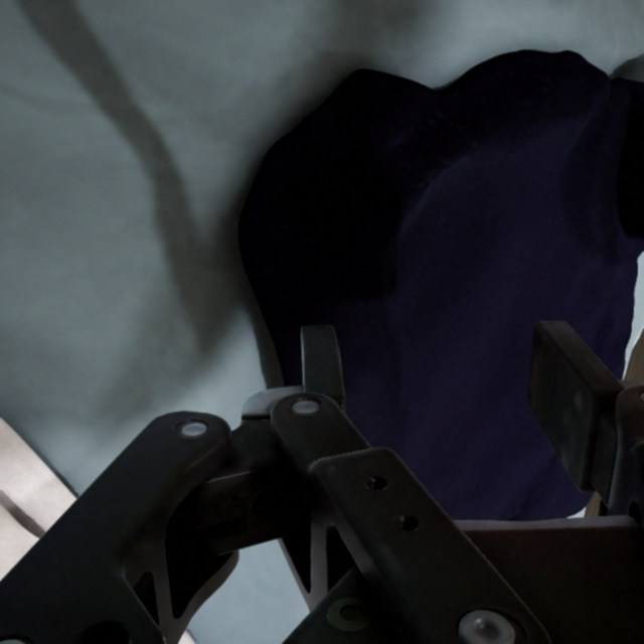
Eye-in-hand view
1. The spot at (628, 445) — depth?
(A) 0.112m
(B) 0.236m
(A)
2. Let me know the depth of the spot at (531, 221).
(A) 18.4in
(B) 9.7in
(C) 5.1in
(B)
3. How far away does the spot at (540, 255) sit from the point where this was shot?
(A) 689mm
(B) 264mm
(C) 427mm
(B)
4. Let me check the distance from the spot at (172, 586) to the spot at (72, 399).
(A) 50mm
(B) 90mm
(B)
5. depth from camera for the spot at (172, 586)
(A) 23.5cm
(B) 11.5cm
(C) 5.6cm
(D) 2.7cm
(B)
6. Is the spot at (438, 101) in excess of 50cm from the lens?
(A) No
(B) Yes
(A)
